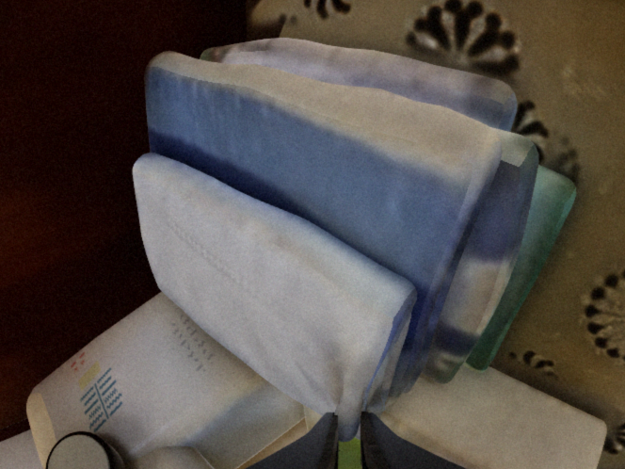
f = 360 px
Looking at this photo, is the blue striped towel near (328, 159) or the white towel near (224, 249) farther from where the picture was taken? The white towel
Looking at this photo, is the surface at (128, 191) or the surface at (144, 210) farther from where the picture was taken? The surface at (128, 191)
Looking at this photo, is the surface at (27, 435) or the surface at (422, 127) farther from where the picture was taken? The surface at (27, 435)
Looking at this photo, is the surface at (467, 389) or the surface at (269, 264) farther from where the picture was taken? The surface at (467, 389)
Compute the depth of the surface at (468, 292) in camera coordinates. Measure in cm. 14.7 centimetres
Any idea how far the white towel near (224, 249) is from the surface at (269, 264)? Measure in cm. 3.4 centimetres
